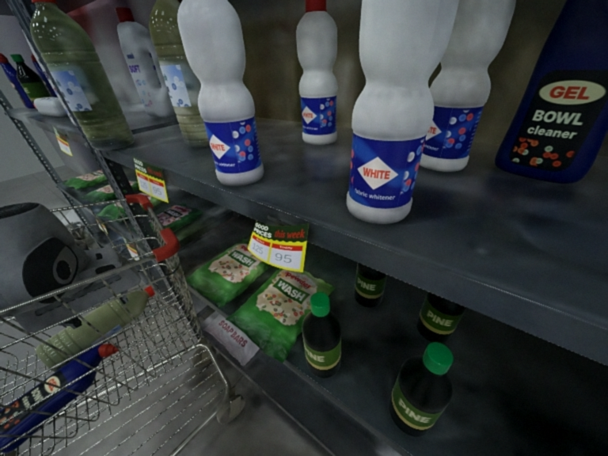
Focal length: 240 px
The green detergent pack at pixel (229, 282) sits 647mm from the camera.
From the lens, the white bottle at pixel (393, 30) is about 153mm away.
Taking depth into account, the pale green liquid bottle at pixel (85, 82) and the silver wire shopping cart at pixel (227, 409) are 927mm apart.
